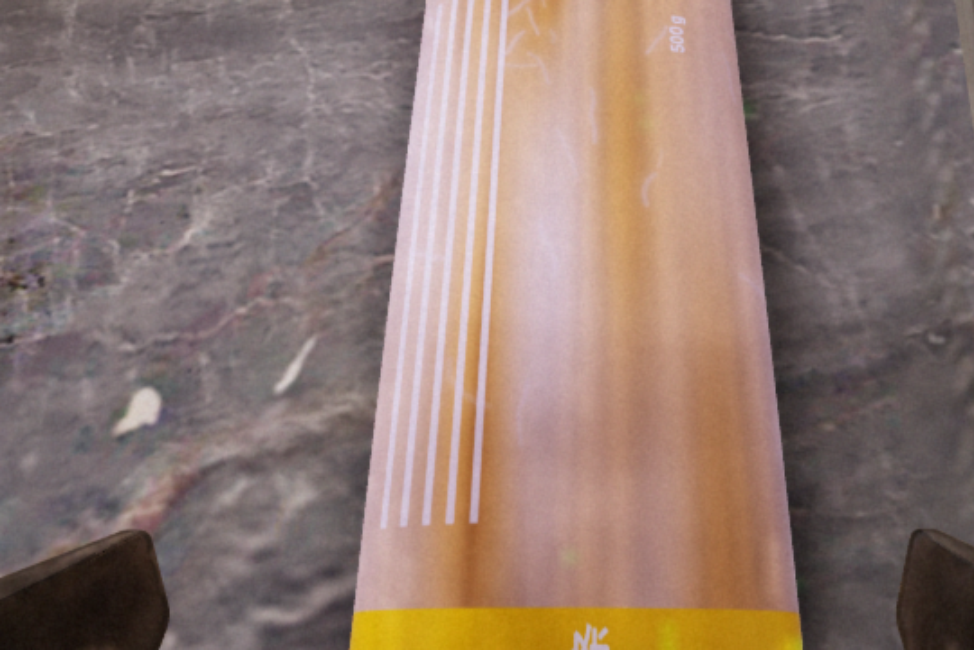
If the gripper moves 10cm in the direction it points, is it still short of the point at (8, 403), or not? no
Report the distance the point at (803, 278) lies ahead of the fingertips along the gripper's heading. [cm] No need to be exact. 9cm
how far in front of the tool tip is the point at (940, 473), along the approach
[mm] 61mm
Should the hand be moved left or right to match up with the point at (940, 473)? right
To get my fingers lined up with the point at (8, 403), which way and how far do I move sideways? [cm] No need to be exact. left 12cm
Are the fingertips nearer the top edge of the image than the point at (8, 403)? no
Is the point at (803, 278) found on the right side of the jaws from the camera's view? yes
